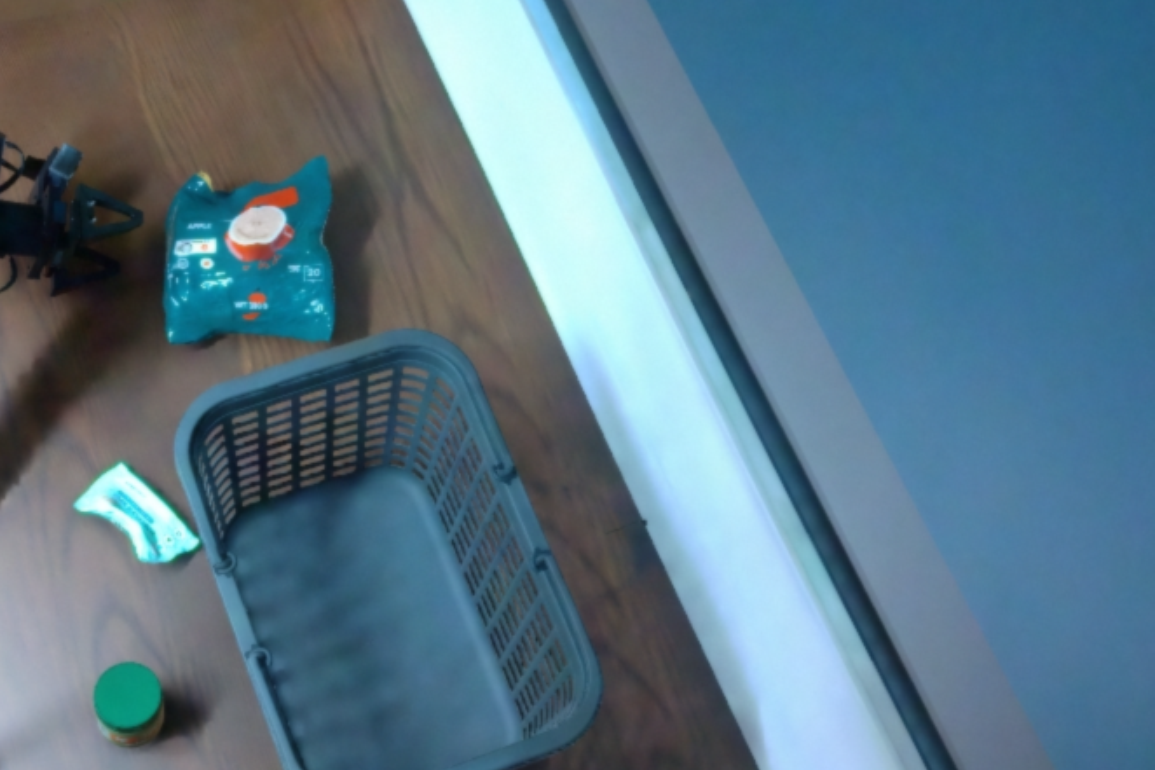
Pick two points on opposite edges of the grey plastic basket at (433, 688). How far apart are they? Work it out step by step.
Real size ≈ 30.2 cm
Edges: (232, 627), (537, 517)
Apparent size = sqrt((537 - 232)^2 + (627 - 517)^2) = 324 px
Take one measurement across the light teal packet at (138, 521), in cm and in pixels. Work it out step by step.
Real size ≈ 11.7 cm
Edges: (94, 481), (175, 555)
Apparent size = sqrt((175 - 94)^2 + (555 - 481)^2) = 110 px
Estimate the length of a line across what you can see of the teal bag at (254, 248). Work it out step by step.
Real size ≈ 17.2 cm
Edges: (167, 250), (325, 248)
Apparent size = sqrt((325 - 167)^2 + (250 - 248)^2) = 158 px
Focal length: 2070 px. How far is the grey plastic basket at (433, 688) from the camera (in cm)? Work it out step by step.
Distance from the camera = focal length * real size / apparent size = 2070 * 30.2 / 324 = 192.9 cm
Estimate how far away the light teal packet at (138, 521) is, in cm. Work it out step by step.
Distance from the camera = focal length * real size / apparent size = 2070 * 11.7 / 110 = 220.2 cm
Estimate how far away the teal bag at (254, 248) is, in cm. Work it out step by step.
Distance from the camera = focal length * real size / apparent size = 2070 * 17.2 / 158 = 225.3 cm
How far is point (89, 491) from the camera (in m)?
2.168
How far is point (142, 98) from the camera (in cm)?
242.2
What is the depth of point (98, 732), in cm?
208.3
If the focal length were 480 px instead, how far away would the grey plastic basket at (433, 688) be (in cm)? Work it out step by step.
Distance from the camera = focal length * real size / apparent size = 480 * 30.2 / 324 = 44.7 cm
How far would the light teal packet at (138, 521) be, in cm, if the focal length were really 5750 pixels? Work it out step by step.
Distance from the camera = focal length * real size / apparent size = 5750 * 11.7 / 110 = 611.6 cm
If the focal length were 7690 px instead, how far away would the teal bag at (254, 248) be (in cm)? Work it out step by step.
Distance from the camera = focal length * real size / apparent size = 7690 * 17.2 / 158 = 837.1 cm
